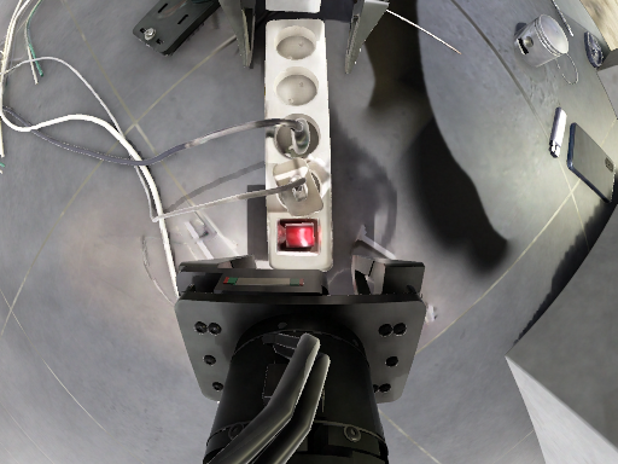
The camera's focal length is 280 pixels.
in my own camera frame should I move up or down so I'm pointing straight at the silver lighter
Up.

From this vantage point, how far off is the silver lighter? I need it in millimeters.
About 262 millimetres.

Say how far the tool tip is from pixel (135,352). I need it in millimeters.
About 261 millimetres.

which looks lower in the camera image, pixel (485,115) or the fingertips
The fingertips.

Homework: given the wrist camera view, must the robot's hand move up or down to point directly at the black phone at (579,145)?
Up.

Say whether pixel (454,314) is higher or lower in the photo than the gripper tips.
Lower.

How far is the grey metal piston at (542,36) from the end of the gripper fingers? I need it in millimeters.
About 391 millimetres.

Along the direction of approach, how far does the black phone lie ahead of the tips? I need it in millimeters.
About 103 millimetres.

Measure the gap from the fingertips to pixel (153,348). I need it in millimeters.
About 232 millimetres.

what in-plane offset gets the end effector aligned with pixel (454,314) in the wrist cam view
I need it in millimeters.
175 millimetres right, then 99 millimetres down.

